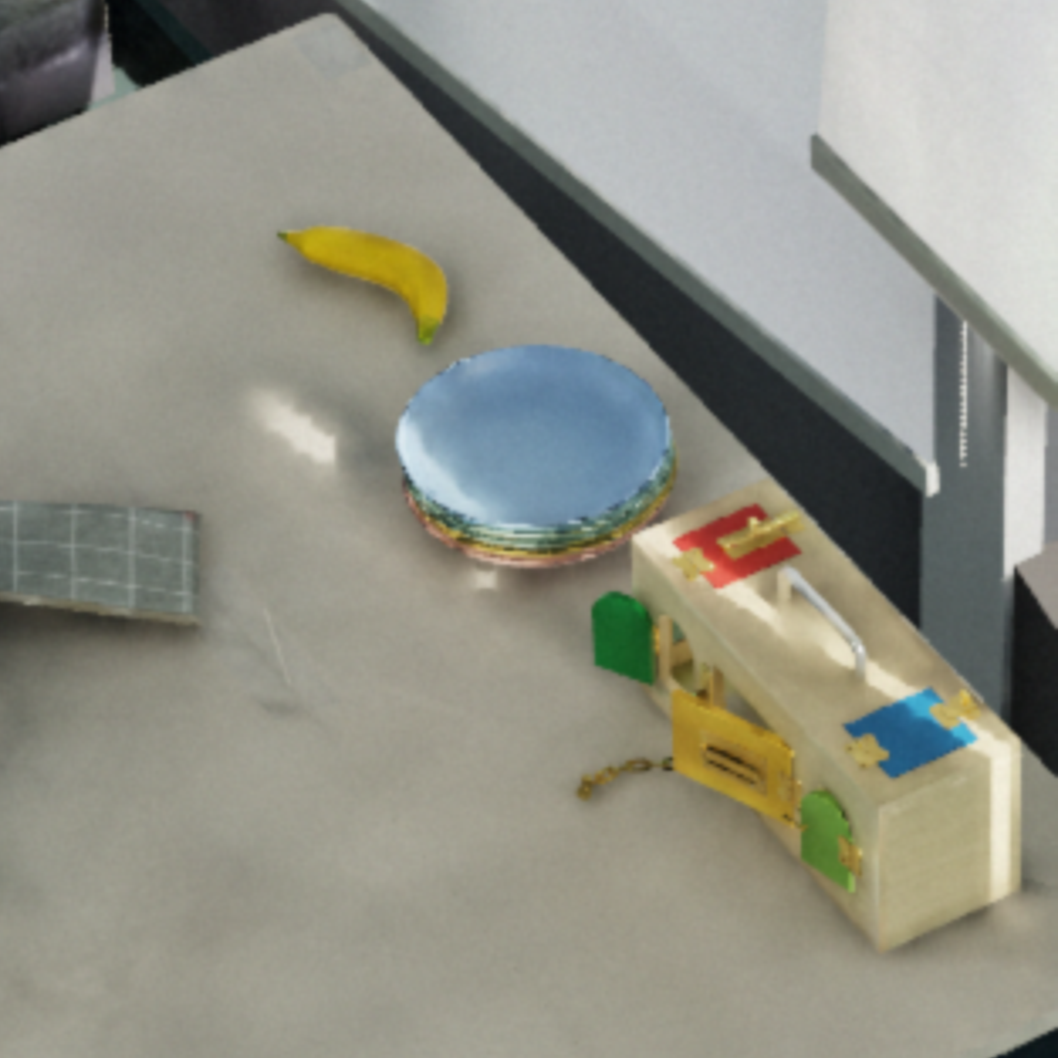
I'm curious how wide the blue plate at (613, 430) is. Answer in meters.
It measures about 0.19 m.
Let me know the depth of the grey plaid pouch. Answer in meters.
4.50 m from the camera.
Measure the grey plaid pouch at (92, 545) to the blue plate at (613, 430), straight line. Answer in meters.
About 0.38 m, straight-line.
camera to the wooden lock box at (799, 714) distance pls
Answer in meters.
Estimated at 4.18 m.
